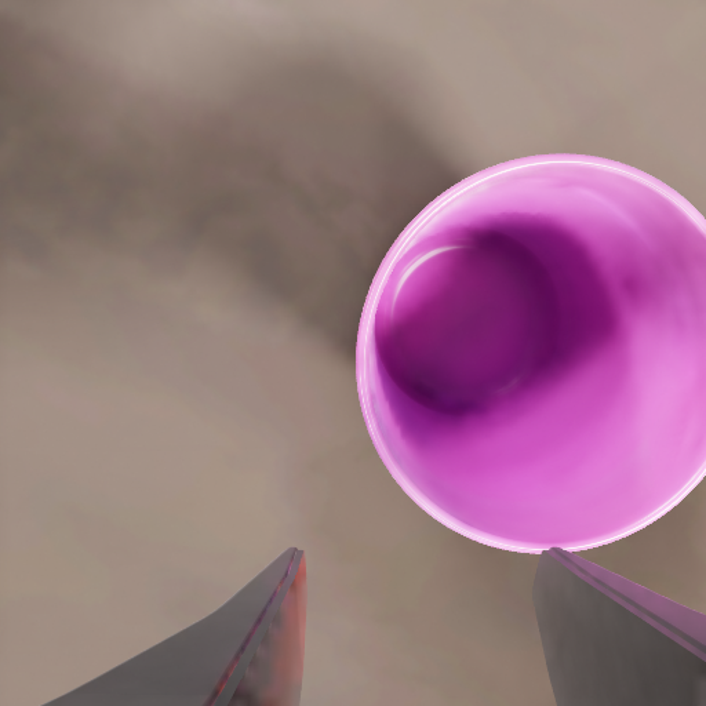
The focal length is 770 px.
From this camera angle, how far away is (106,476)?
0.224 meters

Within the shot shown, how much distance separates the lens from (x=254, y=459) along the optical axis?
0.743ft

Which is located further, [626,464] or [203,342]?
[203,342]

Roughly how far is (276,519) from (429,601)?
2.13 inches

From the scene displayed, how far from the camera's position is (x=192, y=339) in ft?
0.723

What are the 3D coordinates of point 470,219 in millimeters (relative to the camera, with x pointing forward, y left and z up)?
(202, -31, 35)

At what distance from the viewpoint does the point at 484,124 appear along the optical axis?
0.219 meters

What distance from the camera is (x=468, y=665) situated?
9.47 inches

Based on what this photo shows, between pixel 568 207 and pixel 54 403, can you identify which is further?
pixel 54 403

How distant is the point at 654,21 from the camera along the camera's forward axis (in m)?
0.218

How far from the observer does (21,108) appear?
209 millimetres

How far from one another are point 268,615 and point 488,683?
18.7 centimetres

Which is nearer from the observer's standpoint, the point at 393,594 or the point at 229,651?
the point at 229,651

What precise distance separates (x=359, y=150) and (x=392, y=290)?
1.59 inches

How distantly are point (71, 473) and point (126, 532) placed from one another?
0.024 meters

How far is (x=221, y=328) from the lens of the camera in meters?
0.221

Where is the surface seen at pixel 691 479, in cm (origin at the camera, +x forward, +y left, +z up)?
(14.9, -6.5, -2.4)
